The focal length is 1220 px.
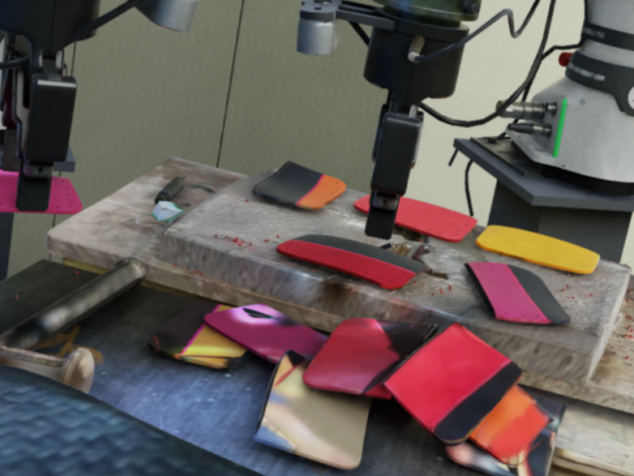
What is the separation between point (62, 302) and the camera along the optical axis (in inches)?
36.08

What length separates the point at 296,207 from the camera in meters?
1.165

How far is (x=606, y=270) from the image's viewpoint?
3.758 ft

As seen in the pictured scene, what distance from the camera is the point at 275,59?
2.161m

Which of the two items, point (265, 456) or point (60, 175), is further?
point (60, 175)

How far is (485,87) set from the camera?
208.7 cm

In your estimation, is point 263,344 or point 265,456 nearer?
point 265,456

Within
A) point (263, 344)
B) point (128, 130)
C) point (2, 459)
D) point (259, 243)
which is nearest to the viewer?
point (2, 459)

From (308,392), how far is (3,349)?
0.680 ft

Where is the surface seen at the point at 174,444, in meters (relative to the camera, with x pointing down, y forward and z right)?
(0.110, 0.664, -0.076)

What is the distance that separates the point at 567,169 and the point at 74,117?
110.1 centimetres

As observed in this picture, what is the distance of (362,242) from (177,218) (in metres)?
0.195

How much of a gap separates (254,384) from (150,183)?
40.2 centimetres

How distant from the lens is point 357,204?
46.49 inches

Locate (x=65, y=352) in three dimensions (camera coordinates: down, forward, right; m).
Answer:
(0.082, 0.897, -0.182)

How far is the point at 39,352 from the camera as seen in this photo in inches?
35.06

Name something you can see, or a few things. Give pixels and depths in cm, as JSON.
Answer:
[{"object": "red black leather panel", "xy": [449, 402], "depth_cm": 85.1}, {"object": "steel hammer", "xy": [55, 321], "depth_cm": 89.2}, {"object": "flat leather panel", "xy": [505, 301], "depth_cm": 99.8}]

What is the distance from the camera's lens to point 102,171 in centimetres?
230.1
